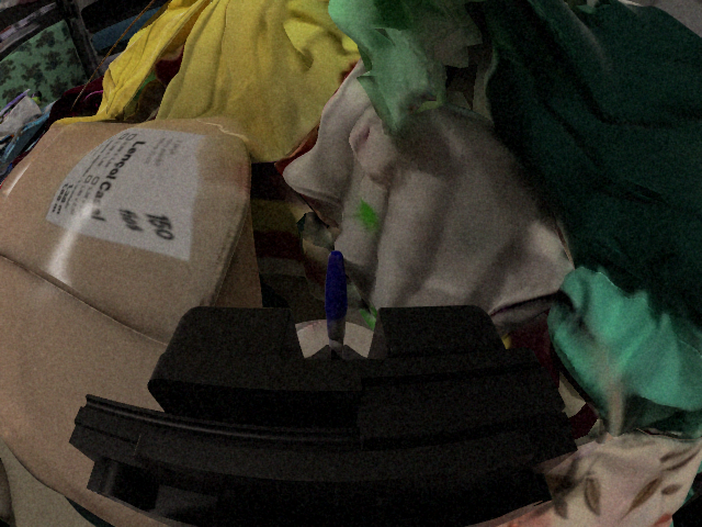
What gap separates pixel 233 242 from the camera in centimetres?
17.5

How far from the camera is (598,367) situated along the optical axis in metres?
0.109

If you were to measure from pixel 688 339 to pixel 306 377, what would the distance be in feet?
0.633

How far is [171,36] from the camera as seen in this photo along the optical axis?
188 millimetres

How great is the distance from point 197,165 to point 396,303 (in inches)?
6.57

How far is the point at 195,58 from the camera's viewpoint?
0.188 metres

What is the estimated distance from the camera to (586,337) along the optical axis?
11.6cm

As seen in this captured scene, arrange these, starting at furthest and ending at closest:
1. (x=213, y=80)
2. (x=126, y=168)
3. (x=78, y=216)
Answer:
(x=213, y=80)
(x=126, y=168)
(x=78, y=216)

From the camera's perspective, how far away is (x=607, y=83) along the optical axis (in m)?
0.134

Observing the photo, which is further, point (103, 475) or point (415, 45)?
point (415, 45)

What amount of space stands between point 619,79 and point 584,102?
65 millimetres

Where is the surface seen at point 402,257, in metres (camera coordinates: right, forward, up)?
(0.032, 0.191, 0.004)

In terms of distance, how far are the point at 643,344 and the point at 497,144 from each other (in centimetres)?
14.2

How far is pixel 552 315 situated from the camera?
14.8 cm

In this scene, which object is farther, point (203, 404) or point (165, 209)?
point (165, 209)

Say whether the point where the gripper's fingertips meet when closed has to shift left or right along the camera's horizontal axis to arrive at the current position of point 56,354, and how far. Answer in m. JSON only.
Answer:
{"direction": "left", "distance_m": 0.161}

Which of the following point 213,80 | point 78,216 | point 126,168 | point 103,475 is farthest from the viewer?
point 213,80

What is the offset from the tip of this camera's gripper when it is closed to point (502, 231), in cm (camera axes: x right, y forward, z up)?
(9.8, 0.9, 6.5)

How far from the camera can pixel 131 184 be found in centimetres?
15.6

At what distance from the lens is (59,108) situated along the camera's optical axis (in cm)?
37.1

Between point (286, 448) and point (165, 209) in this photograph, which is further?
point (165, 209)

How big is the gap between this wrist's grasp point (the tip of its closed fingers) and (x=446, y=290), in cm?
8.7

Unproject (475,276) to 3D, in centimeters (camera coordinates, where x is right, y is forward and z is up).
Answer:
(8.0, 18.8, -0.8)

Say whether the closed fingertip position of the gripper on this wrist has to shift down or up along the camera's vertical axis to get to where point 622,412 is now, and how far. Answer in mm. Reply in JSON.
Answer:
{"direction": "down", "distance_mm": 31}

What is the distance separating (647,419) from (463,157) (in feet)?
0.672

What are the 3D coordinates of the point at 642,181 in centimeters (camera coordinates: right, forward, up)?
(16.6, 11.6, 4.7)

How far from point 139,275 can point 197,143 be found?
0.320ft
